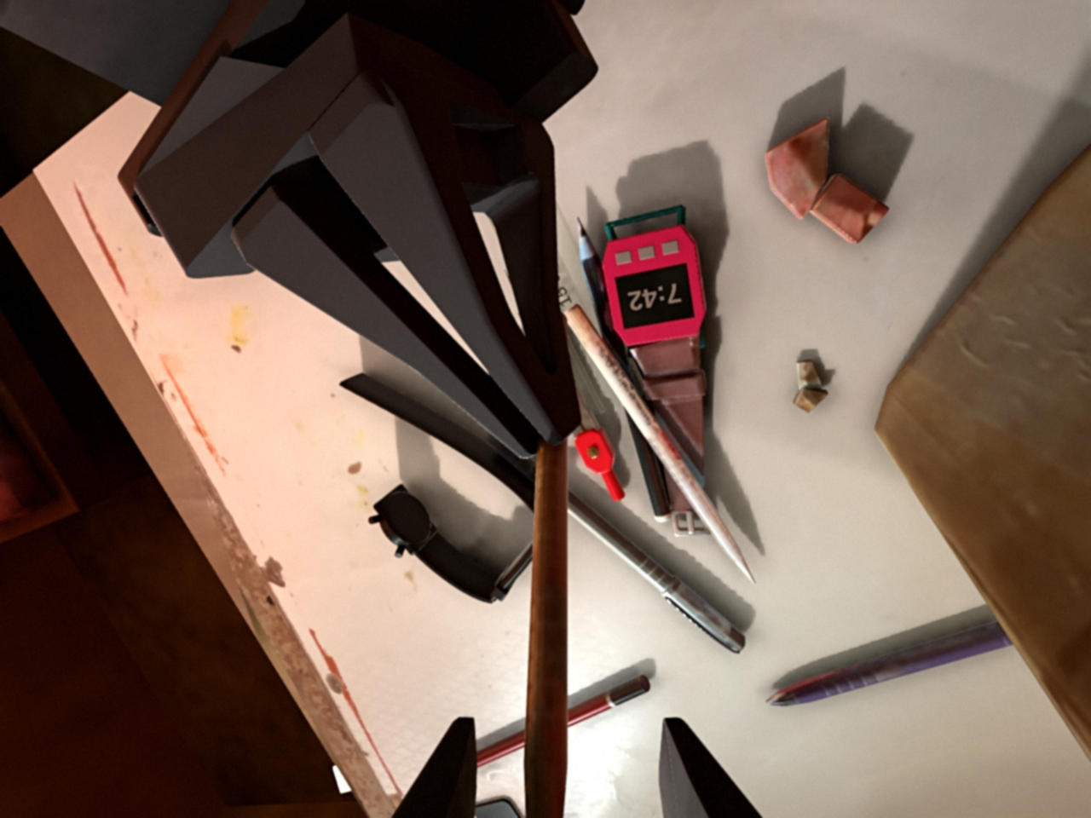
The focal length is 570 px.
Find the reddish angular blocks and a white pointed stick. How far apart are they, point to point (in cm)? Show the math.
Reddish angular blocks: pixel (801, 177), depth ~ 20.1 cm
White pointed stick: pixel (582, 326), depth ~ 23.0 cm
Gap across the image ~ 9.0 cm
Depth gap = 23.0 - 20.1 = 2.9 cm
Total distance = sqrt(gap across the image**2 + depth gap**2) = sqrt(9.0**2 + 2.9**2) = 9.5 cm
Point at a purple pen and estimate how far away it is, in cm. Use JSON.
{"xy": [807, 688], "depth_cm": 26.3}
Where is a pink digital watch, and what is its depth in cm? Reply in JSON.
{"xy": [641, 276], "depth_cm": 22.0}
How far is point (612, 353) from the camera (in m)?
0.240
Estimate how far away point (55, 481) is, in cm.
94.9
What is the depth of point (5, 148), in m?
1.281
